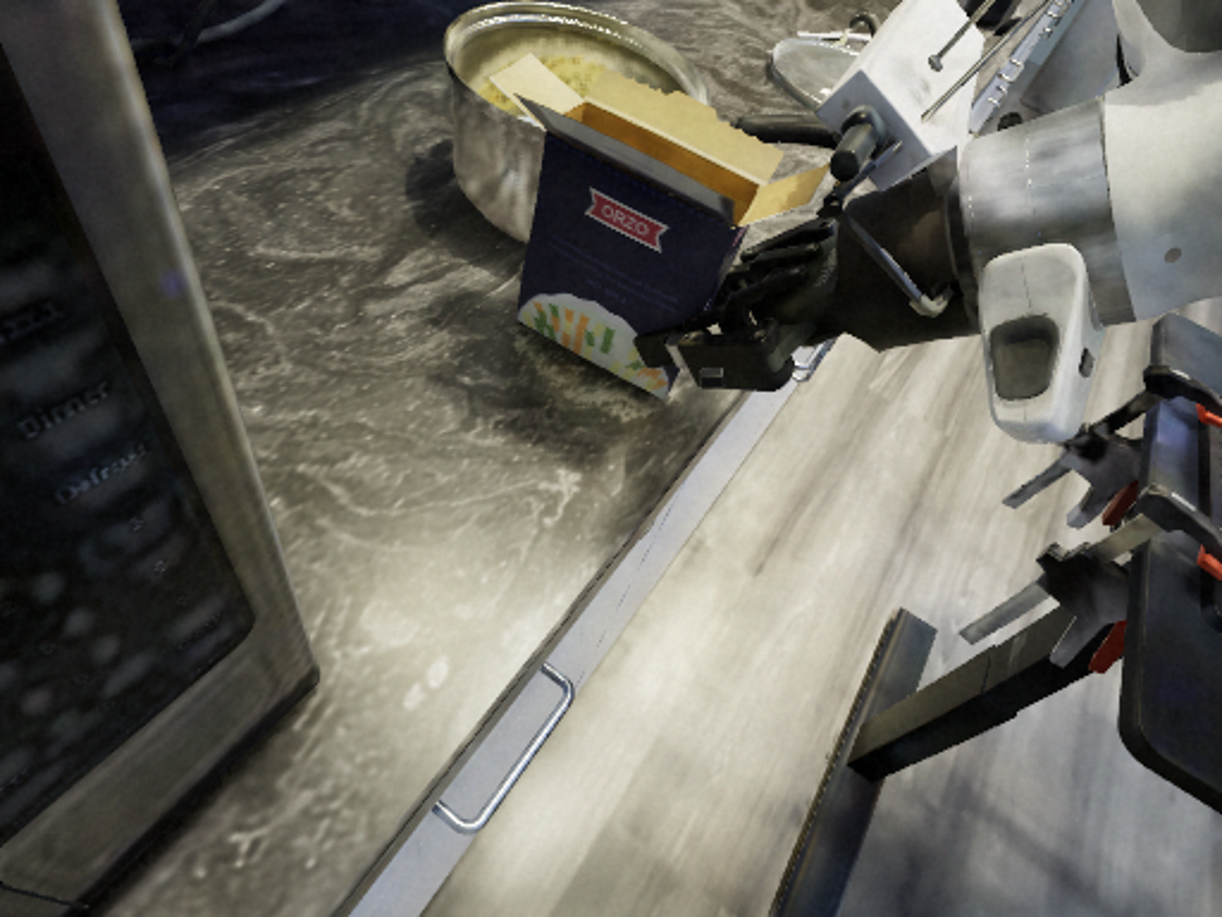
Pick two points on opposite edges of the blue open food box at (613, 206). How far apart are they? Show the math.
True size: about 15.5 cm
Endpoints: (543, 336), (676, 91)
Size in the image = sqrt((676 - 543)^2 + (336 - 91)^2) = 279 px
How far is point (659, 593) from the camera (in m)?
1.35
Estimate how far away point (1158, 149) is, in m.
0.24
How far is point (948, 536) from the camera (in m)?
1.59
